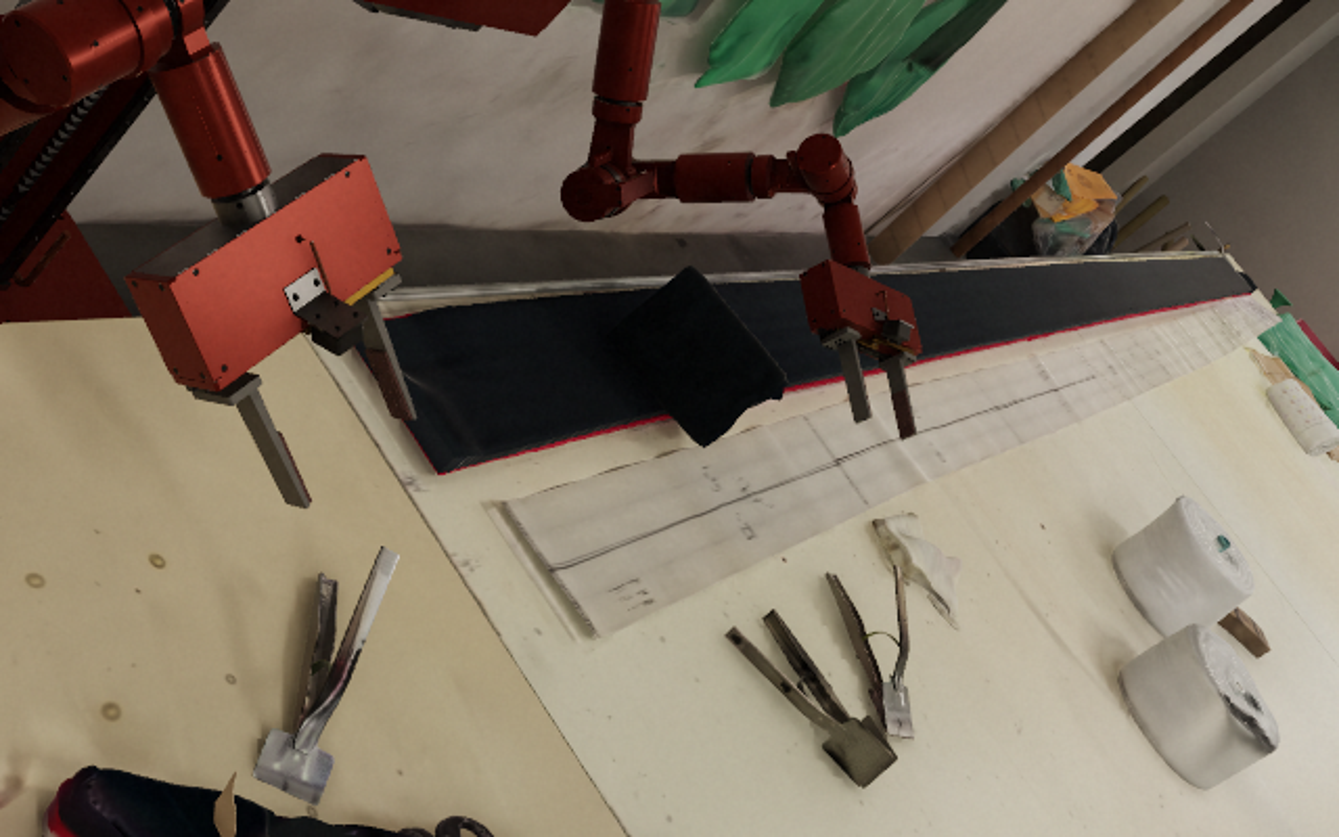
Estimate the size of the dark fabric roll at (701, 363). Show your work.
True size ≈ 15.6 cm
Edges: (647, 299), (742, 412)
Apparent size = √((742 − 647)² + (412 − 299)²) = 148 px
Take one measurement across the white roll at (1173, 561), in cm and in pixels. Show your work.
True size ≈ 18.8 cm
Edges: (1146, 526), (1219, 619)
Apparent size = √((1219 − 1146)² + (619 − 526)²) = 118 px
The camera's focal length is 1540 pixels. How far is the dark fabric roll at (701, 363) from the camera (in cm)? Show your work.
Distance from the camera = focal length × true size / apparent size = 1540 × 15.6 / 148 = 162.3 cm
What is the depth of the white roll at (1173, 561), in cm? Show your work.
Distance from the camera = focal length × true size / apparent size = 1540 × 18.8 / 118 = 245.4 cm
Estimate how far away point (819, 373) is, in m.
2.103
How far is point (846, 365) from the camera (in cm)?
170.0
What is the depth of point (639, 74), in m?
1.776
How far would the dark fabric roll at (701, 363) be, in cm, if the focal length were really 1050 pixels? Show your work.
Distance from the camera = focal length × true size / apparent size = 1050 × 15.6 / 148 = 110.7 cm
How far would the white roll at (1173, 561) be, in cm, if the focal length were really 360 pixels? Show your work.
Distance from the camera = focal length × true size / apparent size = 360 × 18.8 / 118 = 57.4 cm
